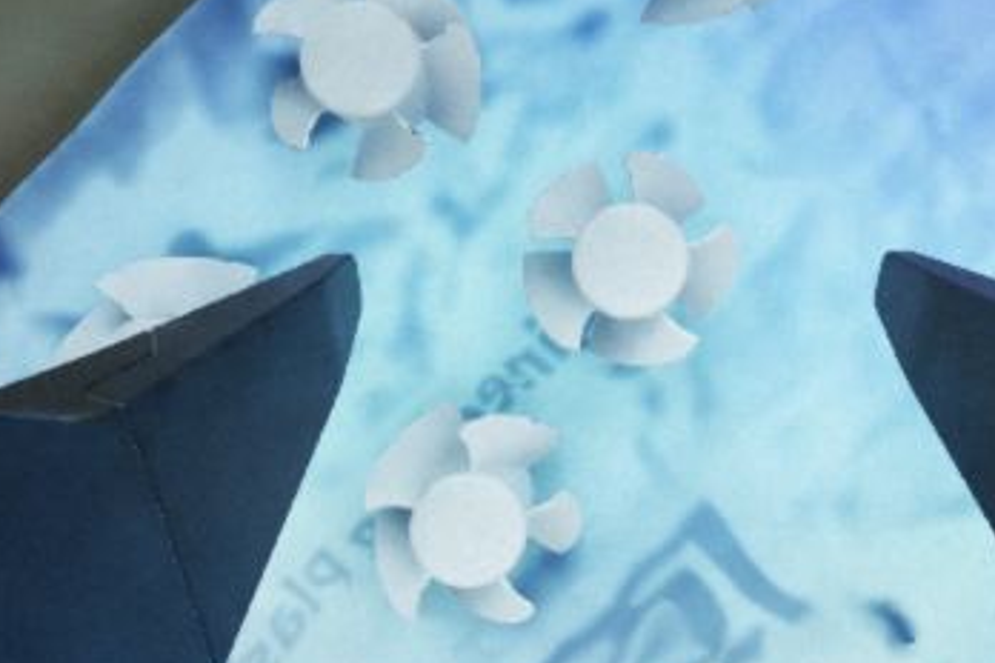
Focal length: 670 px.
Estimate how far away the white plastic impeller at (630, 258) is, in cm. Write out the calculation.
Physical size ≈ 4.7 cm
Opposite edges: (523, 258), (736, 258)
Size in pixels = 736 − 523 = 213 px
Depth = focal length × physical size / size in pixels = 670 × 4.7 / 213 = 14.8 cm
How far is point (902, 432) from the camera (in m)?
0.165
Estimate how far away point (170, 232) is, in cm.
15.1
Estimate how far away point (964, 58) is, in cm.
17.5
